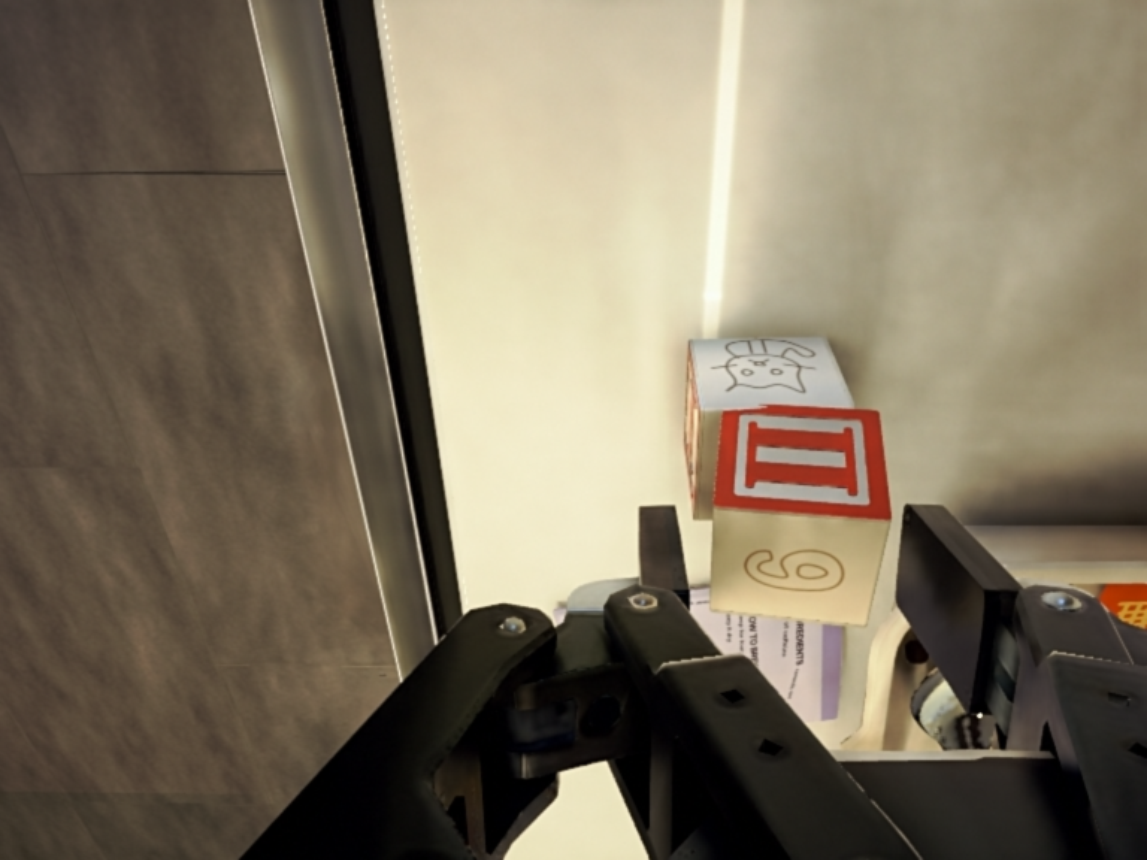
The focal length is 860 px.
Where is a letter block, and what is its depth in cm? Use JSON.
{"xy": [805, 490], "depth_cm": 15.0}
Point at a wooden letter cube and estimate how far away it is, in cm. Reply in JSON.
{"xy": [777, 382], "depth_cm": 17.4}
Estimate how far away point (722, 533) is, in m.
0.152
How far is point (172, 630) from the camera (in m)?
1.547
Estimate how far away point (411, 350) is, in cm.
26.1
